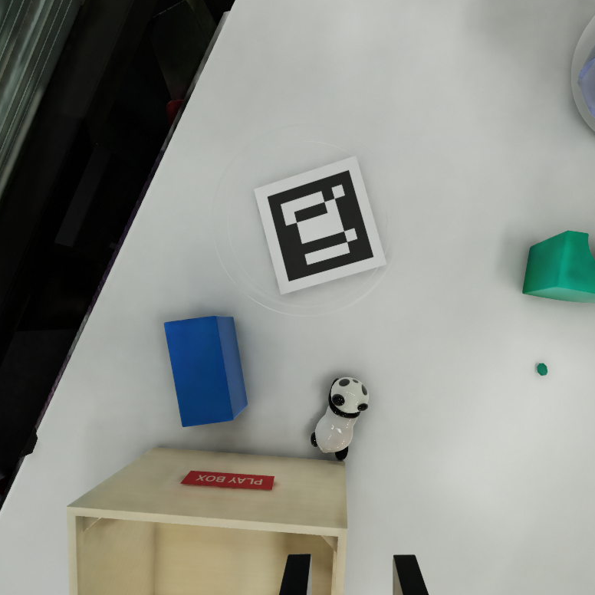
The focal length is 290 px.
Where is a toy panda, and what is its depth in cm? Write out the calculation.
Position in the image: (339, 410)
Edges: (324, 452), (357, 379)
Apparent span = √((357 − 324)² + (452 − 379)²) = 80 px
Real span ≈ 5.0 cm
Distance = focal length × real span / apparent span = 290 × 5.0 / 80 = 18.1 cm
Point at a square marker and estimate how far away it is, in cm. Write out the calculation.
Position in the image: (318, 229)
Edges: (306, 123), (306, 316)
Apparent span = 316 − 123 = 193 px
Real span ≈ 11.6 cm
Distance = focal length × real span / apparent span = 290 × 11.6 / 193 = 17.4 cm
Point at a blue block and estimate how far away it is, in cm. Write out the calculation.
Position in the image: (209, 394)
Edges: (198, 317), (215, 423)
Apparent span = √((215 − 198)² + (423 − 317)²) = 107 px
Real span ≈ 6.0 cm
Distance = focal length × real span / apparent span = 290 × 6.0 / 107 = 16.3 cm
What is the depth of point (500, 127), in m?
0.180
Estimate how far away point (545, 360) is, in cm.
19.0
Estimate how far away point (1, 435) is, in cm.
94.0
